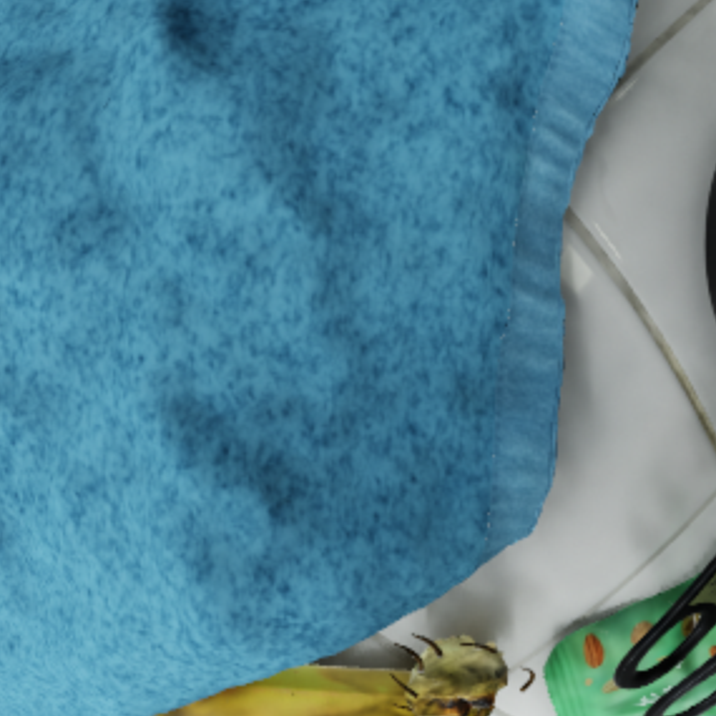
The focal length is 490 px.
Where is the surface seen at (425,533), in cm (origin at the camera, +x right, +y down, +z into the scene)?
(1.4, 3.6, 9.4)

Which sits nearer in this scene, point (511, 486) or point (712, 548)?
point (511, 486)

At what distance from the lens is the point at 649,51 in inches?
3.62

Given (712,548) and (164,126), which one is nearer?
(164,126)

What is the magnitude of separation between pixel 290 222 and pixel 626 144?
0.081 metres

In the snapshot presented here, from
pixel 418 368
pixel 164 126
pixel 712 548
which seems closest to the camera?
pixel 164 126

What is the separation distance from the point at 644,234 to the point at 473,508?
7.7 centimetres

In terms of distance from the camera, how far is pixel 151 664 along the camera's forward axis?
0.093 meters

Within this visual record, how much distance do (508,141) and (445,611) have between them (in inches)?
4.70

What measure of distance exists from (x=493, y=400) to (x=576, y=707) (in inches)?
5.11

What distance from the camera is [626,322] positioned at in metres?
0.107

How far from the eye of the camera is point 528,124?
0.088 metres

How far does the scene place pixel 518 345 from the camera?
0.101 meters

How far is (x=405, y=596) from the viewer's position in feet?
0.308

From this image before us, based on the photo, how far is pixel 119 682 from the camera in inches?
3.68

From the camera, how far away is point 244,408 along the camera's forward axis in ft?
0.316

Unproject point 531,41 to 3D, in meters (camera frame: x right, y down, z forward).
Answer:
(0.036, -0.066, 0.082)

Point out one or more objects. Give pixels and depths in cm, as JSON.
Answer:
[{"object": "blue towel", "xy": [33, 207], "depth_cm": 8.1}]
